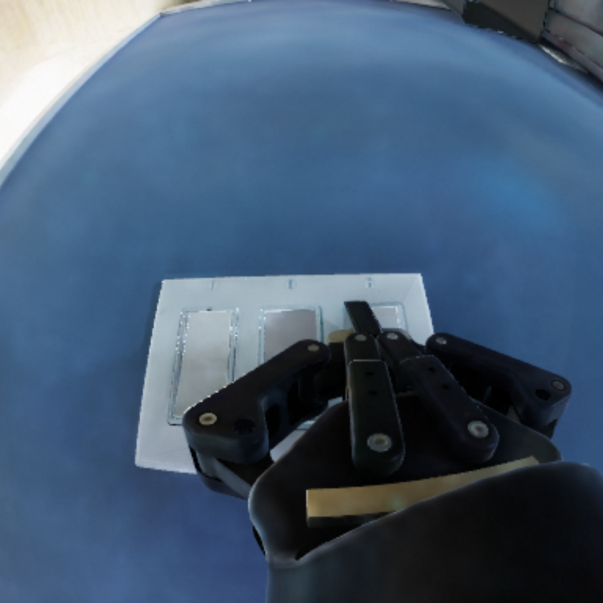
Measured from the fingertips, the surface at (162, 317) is 11 centimeters away.
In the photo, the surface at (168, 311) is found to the left of the gripper.
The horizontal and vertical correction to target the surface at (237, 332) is 6 centimeters left and 1 centimeter down.
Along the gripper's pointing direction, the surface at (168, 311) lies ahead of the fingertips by 2 centimeters.
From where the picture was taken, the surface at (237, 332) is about 18 centimeters away.
